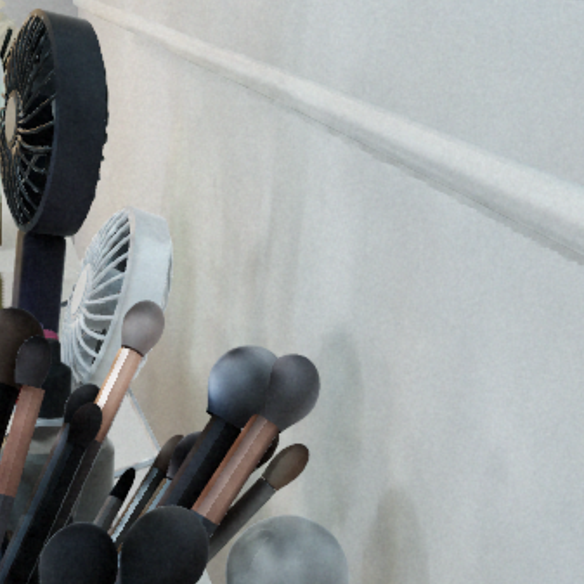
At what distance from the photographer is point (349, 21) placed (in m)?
0.68

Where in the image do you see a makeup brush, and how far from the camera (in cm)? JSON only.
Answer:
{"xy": [92, 571], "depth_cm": 22.4}

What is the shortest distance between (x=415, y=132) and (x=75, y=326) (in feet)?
0.65

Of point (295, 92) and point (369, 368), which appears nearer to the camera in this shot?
point (369, 368)

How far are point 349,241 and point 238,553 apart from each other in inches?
18.92

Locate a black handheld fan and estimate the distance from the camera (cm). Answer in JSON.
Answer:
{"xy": [52, 163], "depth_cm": 50.7}

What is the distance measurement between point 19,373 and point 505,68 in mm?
278

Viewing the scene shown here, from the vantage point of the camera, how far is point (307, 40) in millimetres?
764

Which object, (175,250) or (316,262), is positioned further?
(175,250)

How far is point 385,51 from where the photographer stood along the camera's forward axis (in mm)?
620

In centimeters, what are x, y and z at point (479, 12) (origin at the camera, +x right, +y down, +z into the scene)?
(8.3, -12.4, 50.6)

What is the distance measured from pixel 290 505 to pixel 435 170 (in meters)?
0.35

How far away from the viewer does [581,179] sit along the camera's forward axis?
1.365 ft

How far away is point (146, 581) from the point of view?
0.23 meters

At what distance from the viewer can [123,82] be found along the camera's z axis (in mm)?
1637

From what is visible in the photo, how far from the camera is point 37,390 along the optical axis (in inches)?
11.14

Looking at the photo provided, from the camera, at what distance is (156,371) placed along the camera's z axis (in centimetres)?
137.1

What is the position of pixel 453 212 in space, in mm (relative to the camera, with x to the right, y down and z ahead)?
(76, -38, 529)

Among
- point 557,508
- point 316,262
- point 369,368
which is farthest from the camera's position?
point 316,262
